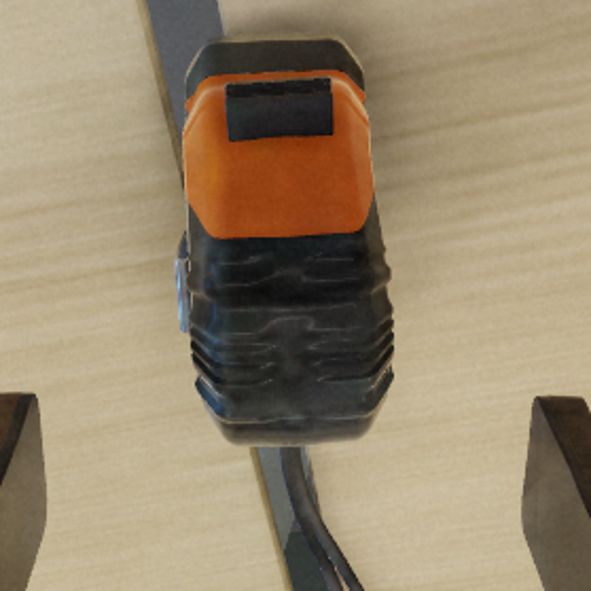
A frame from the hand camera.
The measuring tape @ (299, 172) lies at roughly 20.5 cm from the camera.
The surface at (229, 244) has a depth from the camera of 20.0 cm.
Looking through the camera, the surface at (337, 267) is about 20.1 cm away.
